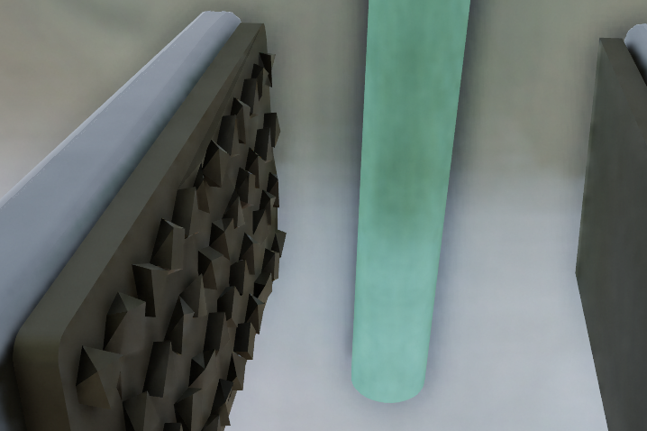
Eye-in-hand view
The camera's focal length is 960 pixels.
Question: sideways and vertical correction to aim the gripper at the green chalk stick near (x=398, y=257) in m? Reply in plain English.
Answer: 0.004 m to the left and 0.016 m down to line up with the green chalk stick near (x=398, y=257).

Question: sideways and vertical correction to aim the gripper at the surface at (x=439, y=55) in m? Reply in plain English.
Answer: 0.001 m to the right and 0.007 m up to line up with the surface at (x=439, y=55).

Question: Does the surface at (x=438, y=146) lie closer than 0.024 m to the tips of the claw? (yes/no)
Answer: Yes

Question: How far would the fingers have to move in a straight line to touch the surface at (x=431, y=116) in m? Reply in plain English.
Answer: Estimated at 0.009 m.

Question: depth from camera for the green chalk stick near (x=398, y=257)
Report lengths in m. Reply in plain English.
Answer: It's roughly 0.106 m from the lens.

